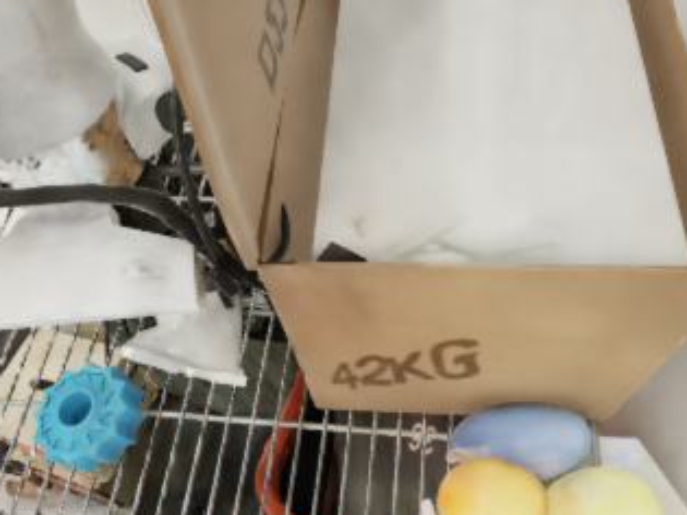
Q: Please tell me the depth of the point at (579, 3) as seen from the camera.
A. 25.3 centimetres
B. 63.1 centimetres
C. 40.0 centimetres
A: C
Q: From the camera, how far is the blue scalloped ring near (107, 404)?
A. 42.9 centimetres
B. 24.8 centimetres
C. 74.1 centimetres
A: A
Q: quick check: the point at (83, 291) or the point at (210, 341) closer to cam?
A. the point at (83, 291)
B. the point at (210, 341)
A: A
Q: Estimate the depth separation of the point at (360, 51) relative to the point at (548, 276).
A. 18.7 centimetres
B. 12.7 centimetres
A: B
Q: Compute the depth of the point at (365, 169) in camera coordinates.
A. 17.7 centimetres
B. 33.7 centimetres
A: B
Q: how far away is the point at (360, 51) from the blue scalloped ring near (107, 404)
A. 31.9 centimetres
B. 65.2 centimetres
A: A
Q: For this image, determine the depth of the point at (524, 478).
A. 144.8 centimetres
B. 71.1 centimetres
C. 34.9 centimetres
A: C
